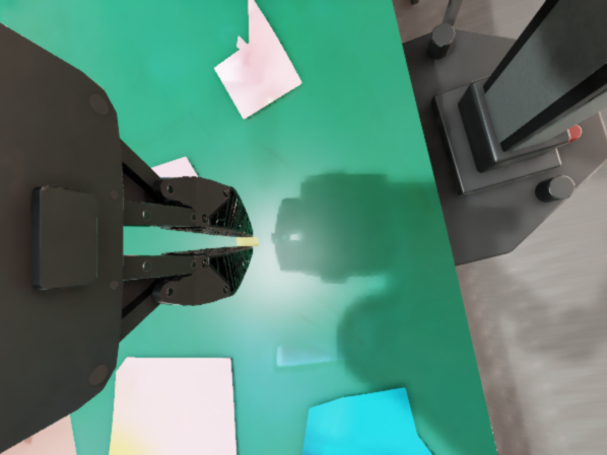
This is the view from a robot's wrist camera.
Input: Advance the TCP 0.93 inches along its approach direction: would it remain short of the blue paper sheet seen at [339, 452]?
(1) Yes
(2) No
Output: (1)
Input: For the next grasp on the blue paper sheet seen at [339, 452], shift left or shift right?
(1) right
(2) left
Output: (1)
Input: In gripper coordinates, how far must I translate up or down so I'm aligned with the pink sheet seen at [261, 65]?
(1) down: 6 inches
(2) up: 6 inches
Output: (2)
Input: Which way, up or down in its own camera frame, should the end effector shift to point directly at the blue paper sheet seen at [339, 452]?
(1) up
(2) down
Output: (2)
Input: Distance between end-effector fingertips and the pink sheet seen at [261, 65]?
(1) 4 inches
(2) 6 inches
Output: (2)
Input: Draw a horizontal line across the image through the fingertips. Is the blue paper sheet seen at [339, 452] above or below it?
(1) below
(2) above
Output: (1)
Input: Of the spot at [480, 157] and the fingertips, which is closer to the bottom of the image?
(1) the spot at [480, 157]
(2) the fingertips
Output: (2)
